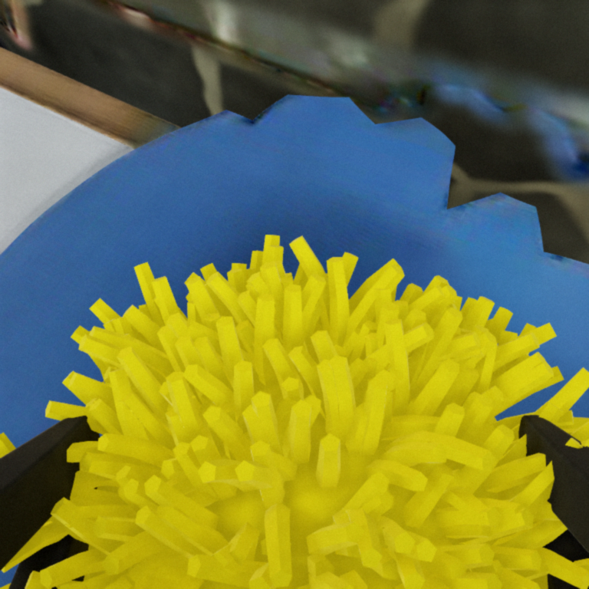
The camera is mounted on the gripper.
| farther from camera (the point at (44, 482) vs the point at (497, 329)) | The point at (497, 329). |
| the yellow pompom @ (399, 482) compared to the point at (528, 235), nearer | The yellow pompom @ (399, 482). |
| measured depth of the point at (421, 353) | 10.6cm. |
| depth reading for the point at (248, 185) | 20.9cm. |
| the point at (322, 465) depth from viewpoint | 9.2cm. |
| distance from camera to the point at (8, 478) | 8.4cm. |
